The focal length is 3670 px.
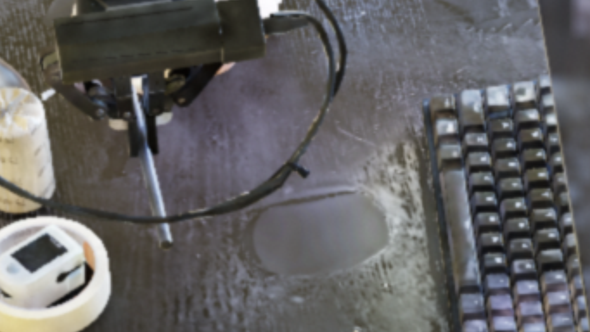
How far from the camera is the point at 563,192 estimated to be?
2.51 metres

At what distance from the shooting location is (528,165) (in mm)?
2534

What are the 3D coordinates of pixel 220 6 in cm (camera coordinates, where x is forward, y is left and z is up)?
(234.4, 4.8, 10.2)

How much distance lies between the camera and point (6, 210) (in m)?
2.57

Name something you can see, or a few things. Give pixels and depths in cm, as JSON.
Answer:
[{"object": "pulse oximeter", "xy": [57, 265], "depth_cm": 249.1}, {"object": "cream masking tape roll", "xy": [68, 324], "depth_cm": 248.2}]

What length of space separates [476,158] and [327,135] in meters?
0.12

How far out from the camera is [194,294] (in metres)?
2.51

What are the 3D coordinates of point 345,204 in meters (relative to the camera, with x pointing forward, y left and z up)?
(2.565, -0.035, -0.027)

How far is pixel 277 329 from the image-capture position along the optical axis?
2487mm

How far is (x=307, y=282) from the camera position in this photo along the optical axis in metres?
2.52

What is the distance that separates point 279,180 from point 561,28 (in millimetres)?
213

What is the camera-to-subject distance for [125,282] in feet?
8.28

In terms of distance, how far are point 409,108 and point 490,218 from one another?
0.512ft

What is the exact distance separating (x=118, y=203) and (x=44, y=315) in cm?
13.6

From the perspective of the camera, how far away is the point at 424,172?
2.58 metres
